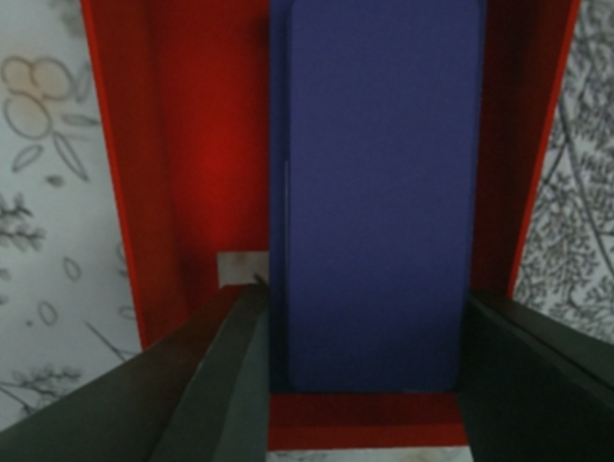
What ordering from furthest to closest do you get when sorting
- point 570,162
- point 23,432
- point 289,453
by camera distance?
point 289,453 > point 570,162 > point 23,432

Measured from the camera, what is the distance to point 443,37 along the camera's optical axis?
68mm

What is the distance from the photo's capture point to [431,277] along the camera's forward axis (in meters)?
0.075

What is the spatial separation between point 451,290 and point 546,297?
0.067m

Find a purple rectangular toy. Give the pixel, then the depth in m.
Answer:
[389, 314], 0.076 m

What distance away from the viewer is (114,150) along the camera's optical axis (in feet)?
0.227

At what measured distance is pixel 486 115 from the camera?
90 mm

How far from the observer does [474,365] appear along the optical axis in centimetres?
7.9

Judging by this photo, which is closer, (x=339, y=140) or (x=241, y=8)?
(x=339, y=140)

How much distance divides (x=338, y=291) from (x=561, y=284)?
7.9 cm

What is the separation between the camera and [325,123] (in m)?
0.070

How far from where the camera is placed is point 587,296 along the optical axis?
13.0 centimetres

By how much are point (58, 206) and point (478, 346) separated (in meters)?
0.090

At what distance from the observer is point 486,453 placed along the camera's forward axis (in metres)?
0.075

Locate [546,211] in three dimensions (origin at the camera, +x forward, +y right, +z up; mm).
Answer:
(117, 55, 5)

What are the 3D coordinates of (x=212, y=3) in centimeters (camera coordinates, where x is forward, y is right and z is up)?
(9.0, -1.7, 4.2)

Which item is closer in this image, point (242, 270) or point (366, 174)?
point (366, 174)
